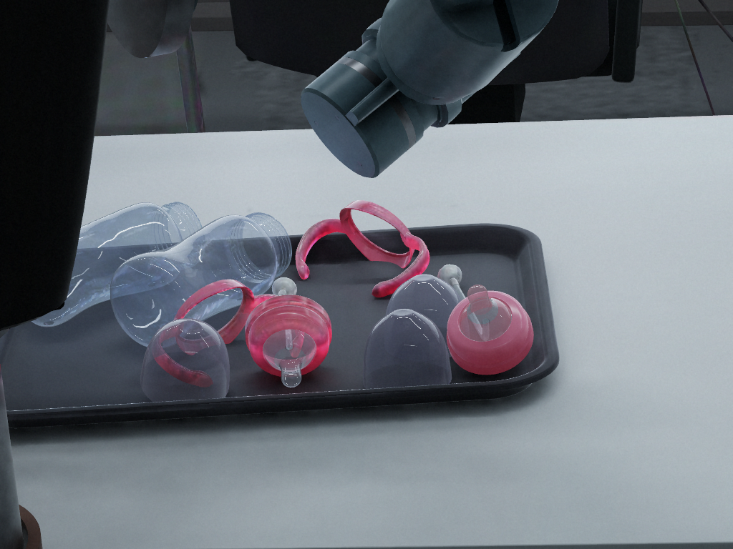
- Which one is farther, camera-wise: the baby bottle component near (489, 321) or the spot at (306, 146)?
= spot at (306, 146)
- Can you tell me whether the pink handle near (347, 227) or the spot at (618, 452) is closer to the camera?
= spot at (618, 452)
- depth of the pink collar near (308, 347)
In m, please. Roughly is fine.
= 1.8
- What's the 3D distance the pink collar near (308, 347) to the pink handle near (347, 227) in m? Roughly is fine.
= 0.2
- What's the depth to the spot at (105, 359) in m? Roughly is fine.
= 1.9
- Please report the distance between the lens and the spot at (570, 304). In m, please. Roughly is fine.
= 1.9
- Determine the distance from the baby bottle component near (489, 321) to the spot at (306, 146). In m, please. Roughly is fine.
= 0.5
